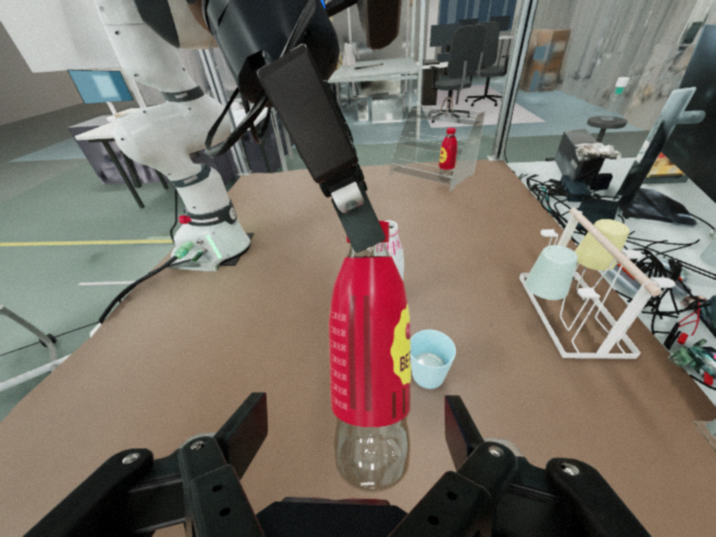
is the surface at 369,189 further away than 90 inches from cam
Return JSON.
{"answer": false}
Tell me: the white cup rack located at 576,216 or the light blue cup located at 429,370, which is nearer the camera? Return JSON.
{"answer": "light blue cup"}
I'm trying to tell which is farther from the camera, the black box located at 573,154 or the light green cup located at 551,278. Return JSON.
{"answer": "black box"}
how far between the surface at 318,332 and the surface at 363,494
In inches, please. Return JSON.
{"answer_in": 12.0}
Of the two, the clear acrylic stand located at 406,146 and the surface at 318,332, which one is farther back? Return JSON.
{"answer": "clear acrylic stand located at 406,146"}
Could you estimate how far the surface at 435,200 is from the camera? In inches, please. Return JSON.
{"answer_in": 42.4}
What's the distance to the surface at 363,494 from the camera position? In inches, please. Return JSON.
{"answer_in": 16.6}
